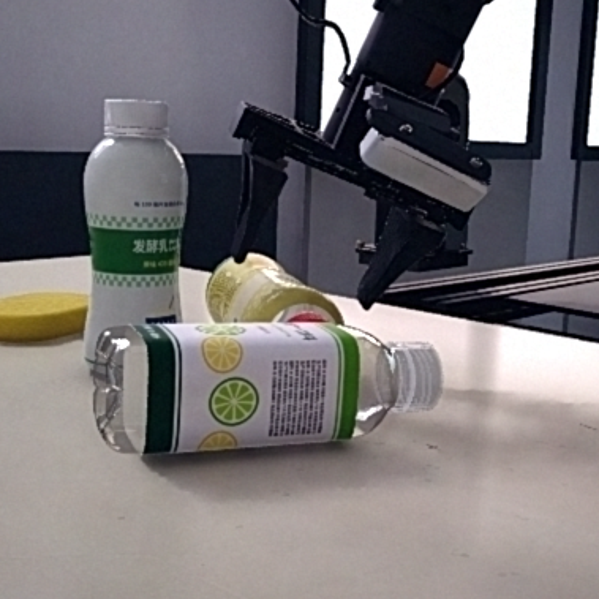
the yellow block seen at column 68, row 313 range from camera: 75.2 cm.
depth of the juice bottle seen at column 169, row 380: 47.4 cm.
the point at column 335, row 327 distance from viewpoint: 52.9 cm.
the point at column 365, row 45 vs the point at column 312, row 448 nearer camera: The point at column 312, row 448.
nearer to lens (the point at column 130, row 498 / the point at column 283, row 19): The point at column 130, row 498.
